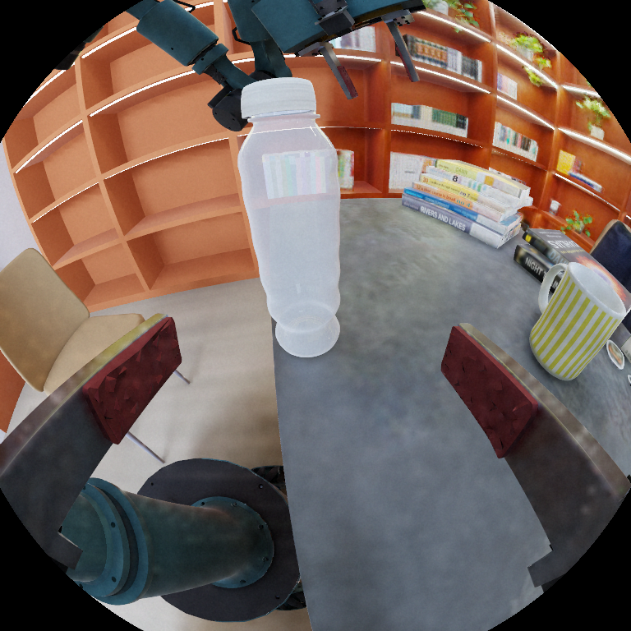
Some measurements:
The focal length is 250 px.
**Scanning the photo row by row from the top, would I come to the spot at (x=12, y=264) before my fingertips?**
Yes.

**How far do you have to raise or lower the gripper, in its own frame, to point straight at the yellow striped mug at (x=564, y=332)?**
3.1 cm down.

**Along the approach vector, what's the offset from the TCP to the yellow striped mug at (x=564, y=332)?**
6.4 cm.

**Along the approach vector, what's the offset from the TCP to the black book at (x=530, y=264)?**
23.3 cm.

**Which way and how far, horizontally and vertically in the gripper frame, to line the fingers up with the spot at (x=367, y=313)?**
5.2 cm to the right, 5.2 cm down.

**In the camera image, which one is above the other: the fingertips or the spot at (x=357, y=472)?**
The fingertips.

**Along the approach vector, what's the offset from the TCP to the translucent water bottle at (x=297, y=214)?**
6.6 cm.

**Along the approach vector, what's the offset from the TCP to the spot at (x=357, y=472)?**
2.4 cm.

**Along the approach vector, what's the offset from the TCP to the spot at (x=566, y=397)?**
4.1 cm.

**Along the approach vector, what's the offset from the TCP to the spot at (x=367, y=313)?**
16.2 cm.

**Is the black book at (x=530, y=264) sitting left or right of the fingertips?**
Right.

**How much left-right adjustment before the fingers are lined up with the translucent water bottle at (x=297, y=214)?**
0.8 cm to the left.

